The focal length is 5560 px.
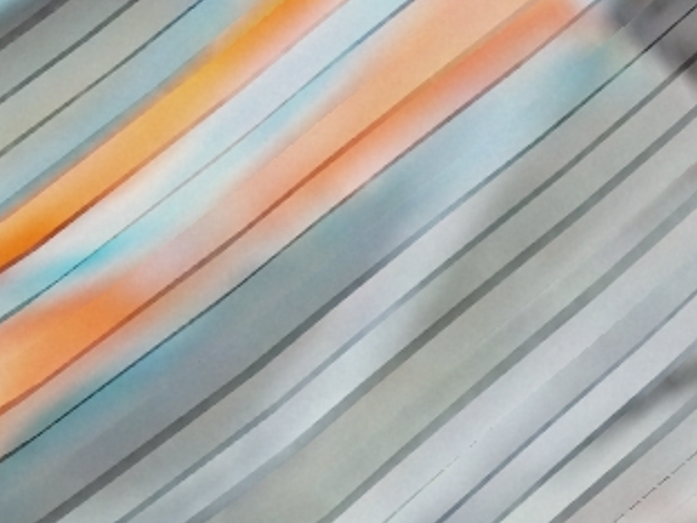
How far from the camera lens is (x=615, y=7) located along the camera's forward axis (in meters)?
0.58

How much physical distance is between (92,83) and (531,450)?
67 millimetres

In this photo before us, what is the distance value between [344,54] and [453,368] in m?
0.04

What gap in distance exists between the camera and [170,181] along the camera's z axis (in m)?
0.56

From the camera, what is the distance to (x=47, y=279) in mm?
558

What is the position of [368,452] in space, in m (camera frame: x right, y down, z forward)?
(0.002, 0.020, 0.581)

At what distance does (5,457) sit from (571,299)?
65mm

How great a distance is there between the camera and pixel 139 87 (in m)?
0.56

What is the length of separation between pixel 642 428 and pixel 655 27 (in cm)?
4.4

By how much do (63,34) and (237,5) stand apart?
0.02 meters

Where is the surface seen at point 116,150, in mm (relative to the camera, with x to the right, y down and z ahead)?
(-23, -11, 557)

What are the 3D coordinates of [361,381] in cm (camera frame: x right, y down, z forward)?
(0.1, 1.3, 57.8)

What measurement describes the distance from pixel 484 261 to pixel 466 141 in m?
0.01

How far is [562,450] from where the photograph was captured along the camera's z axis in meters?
0.59

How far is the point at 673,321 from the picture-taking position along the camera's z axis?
59.5cm

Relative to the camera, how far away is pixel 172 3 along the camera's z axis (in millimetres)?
558

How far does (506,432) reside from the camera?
588 mm

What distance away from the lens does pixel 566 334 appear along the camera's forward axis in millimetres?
587
